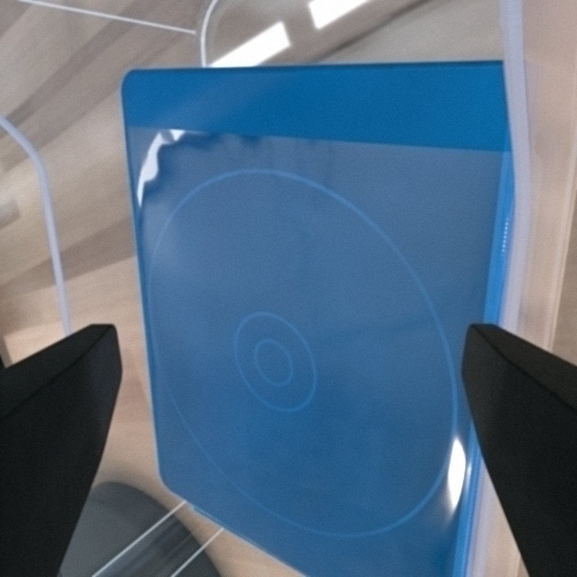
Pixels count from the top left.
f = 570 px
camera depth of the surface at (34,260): 34.9 centimetres
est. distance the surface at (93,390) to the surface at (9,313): 34.8 centimetres
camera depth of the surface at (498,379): 7.7 centimetres
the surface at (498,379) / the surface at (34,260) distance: 32.9 centimetres
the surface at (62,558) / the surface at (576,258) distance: 15.6 centimetres
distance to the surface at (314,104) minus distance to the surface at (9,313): -23.8 centimetres
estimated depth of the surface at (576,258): 17.0 centimetres
